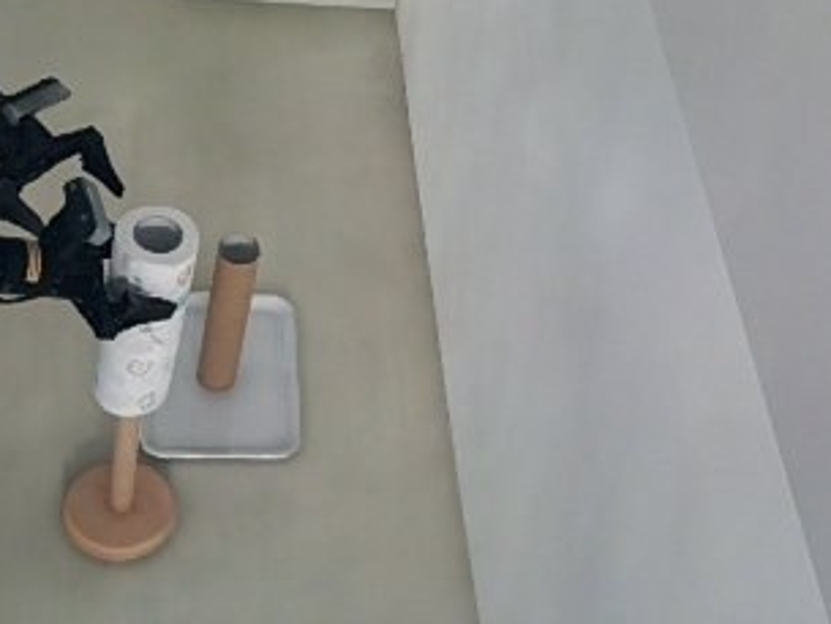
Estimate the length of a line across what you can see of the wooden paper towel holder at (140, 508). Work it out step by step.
Physical span ≈ 12.4 cm
Opposite edges: (60, 515), (160, 472)
Span in the image = sqrt((160 - 60)^2 + (515 - 472)^2) = 109 px
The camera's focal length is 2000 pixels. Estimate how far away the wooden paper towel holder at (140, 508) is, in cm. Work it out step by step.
Distance from the camera = focal length * physical span / span in the image = 2000 * 12.4 / 109 = 227.5 cm
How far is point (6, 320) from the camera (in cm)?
250.7
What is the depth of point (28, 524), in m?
2.303
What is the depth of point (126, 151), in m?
2.766
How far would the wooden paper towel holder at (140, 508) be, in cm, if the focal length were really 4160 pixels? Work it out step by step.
Distance from the camera = focal length * physical span / span in the image = 4160 * 12.4 / 109 = 473.2 cm
